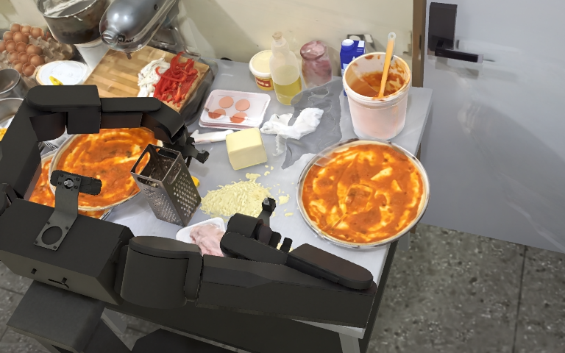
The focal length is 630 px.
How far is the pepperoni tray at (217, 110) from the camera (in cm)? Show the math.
Physical size ≈ 19.5 cm
Opposite edges: (205, 105), (266, 111)
Apparent size = √((266 - 205)² + (111 - 105)²) = 61 px
Distance from the camera = focal length · physical size / apparent size = 630 · 19.5 / 61 = 201.4 cm
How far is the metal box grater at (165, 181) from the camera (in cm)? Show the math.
Physical size ≈ 23.5 cm
Opposite edges: (146, 147), (189, 222)
Apparent size = √((189 - 146)² + (222 - 147)²) = 86 px
Distance from the camera = focal length · physical size / apparent size = 630 · 23.5 / 86 = 172.2 cm
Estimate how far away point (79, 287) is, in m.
1.185
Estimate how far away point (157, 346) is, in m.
2.138
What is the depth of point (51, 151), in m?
1.884
